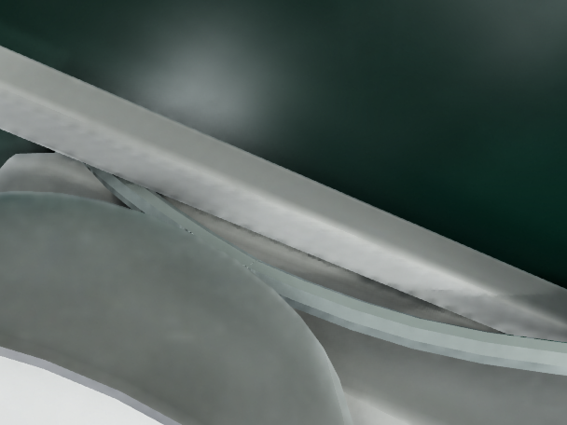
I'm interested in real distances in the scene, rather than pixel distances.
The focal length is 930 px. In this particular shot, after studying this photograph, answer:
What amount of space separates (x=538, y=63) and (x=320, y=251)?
0.042 metres

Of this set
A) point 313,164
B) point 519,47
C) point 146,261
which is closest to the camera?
point 146,261

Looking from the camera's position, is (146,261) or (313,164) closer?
(146,261)

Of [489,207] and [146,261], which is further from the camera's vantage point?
[489,207]

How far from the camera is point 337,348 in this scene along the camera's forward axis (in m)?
0.135

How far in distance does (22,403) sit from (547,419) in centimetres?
7.4

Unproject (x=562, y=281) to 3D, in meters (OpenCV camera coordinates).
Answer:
(0.048, 0.012, 0.155)

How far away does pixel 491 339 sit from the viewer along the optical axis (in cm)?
11.1

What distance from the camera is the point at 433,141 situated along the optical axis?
14.5 cm

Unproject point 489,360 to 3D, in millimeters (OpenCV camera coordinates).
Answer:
(25, 18, 111)

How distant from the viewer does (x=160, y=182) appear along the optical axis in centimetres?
14.1

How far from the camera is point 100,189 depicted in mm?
147

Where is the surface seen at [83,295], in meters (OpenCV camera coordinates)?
(-0.019, 0.008, 0.090)

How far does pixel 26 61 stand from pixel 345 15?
0.048 metres

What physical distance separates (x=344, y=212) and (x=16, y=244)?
59 millimetres

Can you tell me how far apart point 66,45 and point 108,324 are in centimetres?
7.5

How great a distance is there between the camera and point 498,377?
0.140 metres

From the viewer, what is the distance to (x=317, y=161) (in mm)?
153

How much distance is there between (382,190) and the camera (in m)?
0.153

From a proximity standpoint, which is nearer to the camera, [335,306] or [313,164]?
[335,306]

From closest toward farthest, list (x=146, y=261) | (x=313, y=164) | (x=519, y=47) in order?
(x=146, y=261) → (x=519, y=47) → (x=313, y=164)

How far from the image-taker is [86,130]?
0.138 metres
